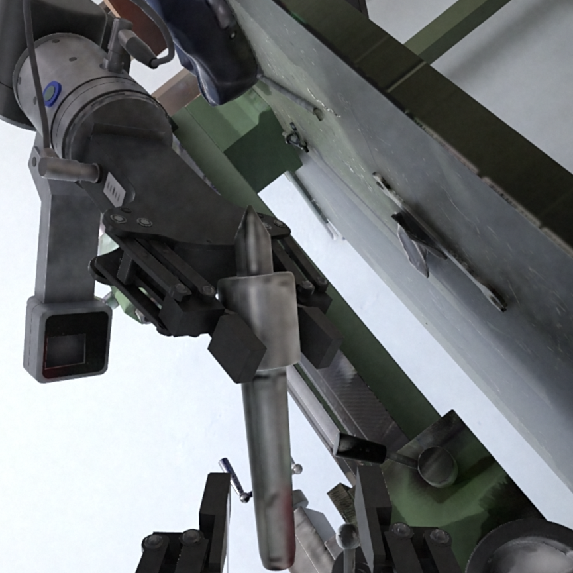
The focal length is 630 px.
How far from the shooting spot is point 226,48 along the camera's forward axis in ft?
1.908

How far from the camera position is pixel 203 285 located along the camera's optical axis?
22.3cm

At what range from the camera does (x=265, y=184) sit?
858 millimetres

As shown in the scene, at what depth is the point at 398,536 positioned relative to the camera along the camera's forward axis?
0.172 meters

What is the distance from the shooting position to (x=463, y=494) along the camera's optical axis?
0.455 m

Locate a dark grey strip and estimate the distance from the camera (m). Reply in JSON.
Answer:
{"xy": [421, 249], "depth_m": 0.534}

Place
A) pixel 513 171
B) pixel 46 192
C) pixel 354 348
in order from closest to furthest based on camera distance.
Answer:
pixel 513 171 < pixel 46 192 < pixel 354 348

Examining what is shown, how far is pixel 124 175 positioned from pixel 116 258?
39 millimetres

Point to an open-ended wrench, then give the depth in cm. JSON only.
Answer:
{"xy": [490, 293], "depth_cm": 44.1}

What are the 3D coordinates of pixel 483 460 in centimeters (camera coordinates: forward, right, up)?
(45.9, 14.3, -12.5)

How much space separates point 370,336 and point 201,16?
33.1 centimetres

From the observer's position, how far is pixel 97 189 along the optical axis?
0.286m

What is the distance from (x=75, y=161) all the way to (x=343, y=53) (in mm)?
186

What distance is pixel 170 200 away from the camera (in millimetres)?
264

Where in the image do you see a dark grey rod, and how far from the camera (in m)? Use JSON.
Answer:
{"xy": [300, 101], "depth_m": 0.551}

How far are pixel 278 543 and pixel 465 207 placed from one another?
0.731 ft

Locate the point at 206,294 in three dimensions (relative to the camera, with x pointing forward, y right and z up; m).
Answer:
(0.218, -0.028, -0.003)

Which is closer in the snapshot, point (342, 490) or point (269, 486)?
point (269, 486)

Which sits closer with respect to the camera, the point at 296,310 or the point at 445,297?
the point at 296,310

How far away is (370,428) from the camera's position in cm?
52.6
